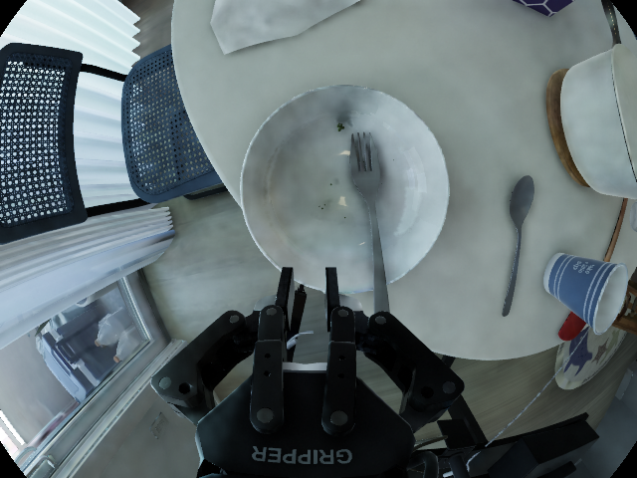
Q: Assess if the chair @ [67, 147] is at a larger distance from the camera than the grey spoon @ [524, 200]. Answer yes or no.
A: Yes
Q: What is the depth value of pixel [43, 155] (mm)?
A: About 307 millimetres
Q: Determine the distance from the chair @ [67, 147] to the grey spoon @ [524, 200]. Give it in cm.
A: About 84.7 centimetres
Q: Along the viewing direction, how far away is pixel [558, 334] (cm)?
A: About 28.1 centimetres
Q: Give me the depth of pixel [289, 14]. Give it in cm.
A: About 21.1 centimetres
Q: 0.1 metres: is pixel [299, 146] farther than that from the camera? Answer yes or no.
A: Yes
